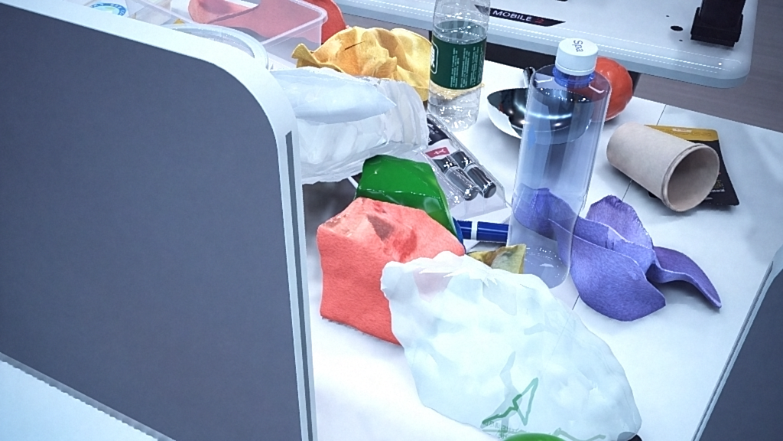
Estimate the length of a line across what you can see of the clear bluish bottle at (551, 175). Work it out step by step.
True size ~ 6.2 cm
Edge pixels: (517, 167), (590, 184)
Apparent size = sqrt((590 - 517)**2 + (184 - 167)**2) = 75 px
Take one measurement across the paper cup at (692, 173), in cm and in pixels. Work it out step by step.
True size ~ 7.1 cm
Edge pixels: (674, 210), (706, 146)
Apparent size = sqrt((706 - 674)**2 + (210 - 146)**2) = 72 px
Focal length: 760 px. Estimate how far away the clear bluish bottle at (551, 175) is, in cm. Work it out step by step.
Depth = focal length * true size / apparent size = 760 * 6.2 / 75 = 62.8 cm
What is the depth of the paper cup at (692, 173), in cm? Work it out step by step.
Depth = focal length * true size / apparent size = 760 * 7.1 / 72 = 74.9 cm
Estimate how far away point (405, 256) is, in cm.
59.4
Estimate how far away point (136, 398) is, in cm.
52.9
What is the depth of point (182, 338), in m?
0.453
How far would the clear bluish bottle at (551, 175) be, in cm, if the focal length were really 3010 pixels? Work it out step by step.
Depth = focal length * true size / apparent size = 3010 * 6.2 / 75 = 248.8 cm
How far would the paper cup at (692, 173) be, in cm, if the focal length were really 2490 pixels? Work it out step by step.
Depth = focal length * true size / apparent size = 2490 * 7.1 / 72 = 245.5 cm
